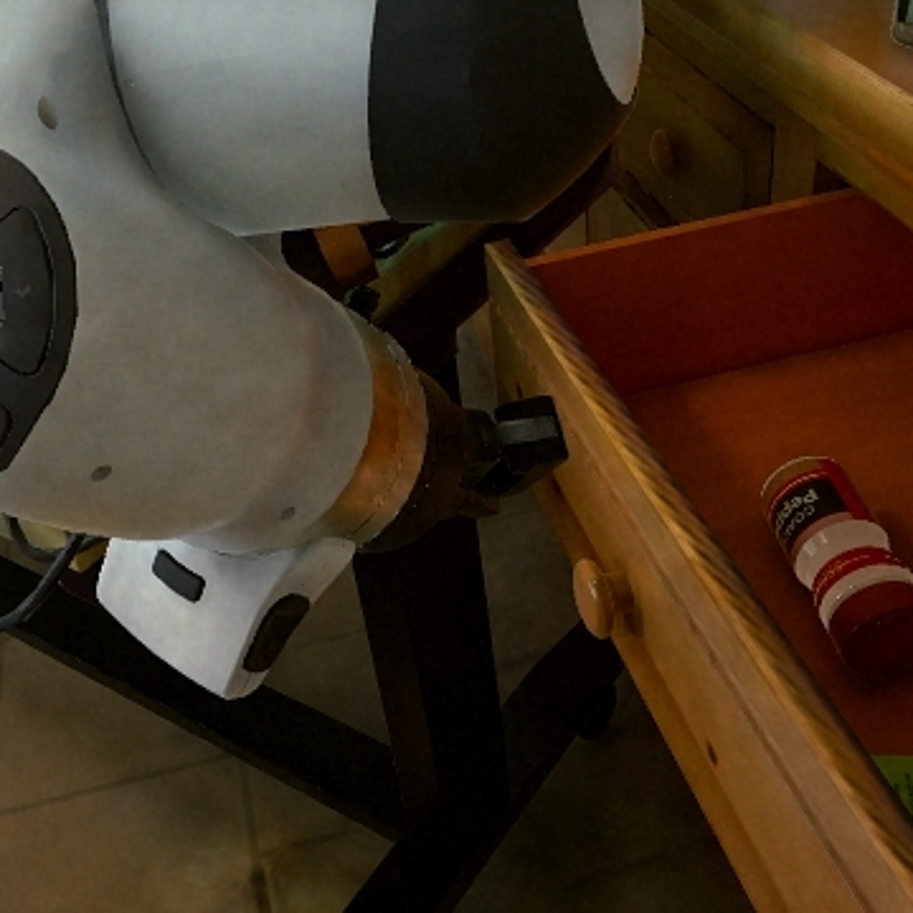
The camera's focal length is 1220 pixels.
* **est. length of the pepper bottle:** 0.135 meters.
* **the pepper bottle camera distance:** 0.633 meters.
